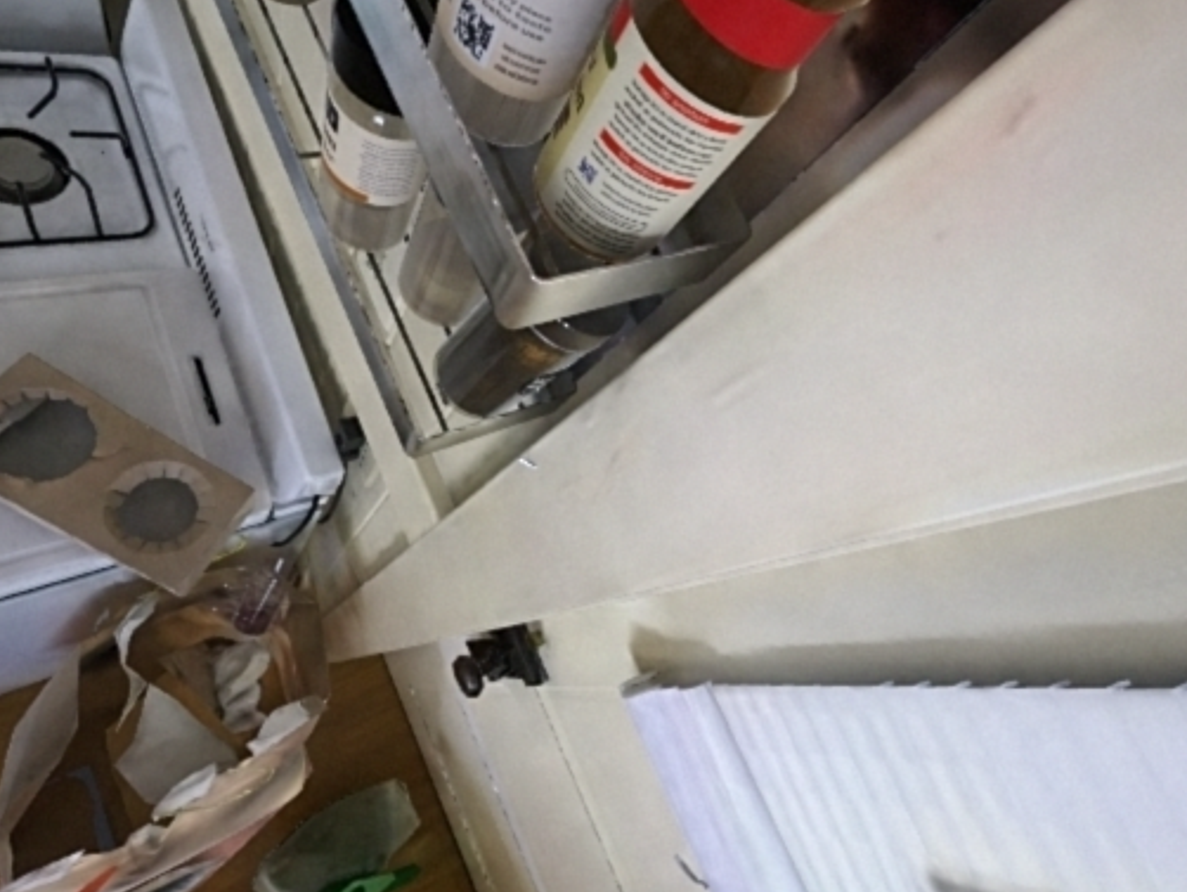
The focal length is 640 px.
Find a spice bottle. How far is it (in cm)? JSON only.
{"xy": [646, 88], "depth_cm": 14.4}
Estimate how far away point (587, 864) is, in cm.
83.4
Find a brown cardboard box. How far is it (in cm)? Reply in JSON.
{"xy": [140, 526], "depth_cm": 61.4}
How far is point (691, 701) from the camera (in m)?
0.465
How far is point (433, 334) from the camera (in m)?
0.438
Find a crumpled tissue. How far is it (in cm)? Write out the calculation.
Location: (240, 668)
Edge pixels: (237, 644), (254, 728)
Apparent size = sqrt((254 - 237)**2 + (728 - 644)**2) = 86 px
Physical size ~ 10.3 cm
Distance from the camera = focal length * physical size / apparent size = 640 * 10.3 / 86 = 76.7 cm
